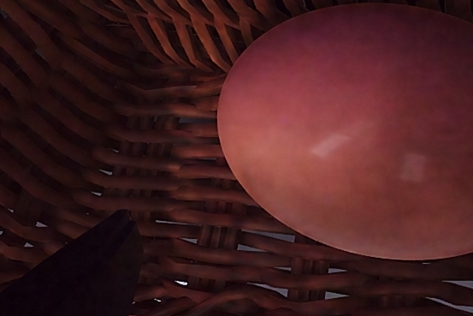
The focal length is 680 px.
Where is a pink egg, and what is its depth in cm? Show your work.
Pixel: (302, 116)
Opposite edges: (371, 256), (413, 6)
Size in pixels = sqrt((413 - 371)^2 + (256 - 6)^2) = 254 px
Physical size ≈ 4.0 cm
Distance from the camera = focal length * physical size / size in pixels = 680 * 4.0 / 254 = 10.7 cm
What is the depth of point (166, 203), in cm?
15.2
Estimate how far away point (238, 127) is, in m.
0.108
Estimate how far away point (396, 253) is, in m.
0.108
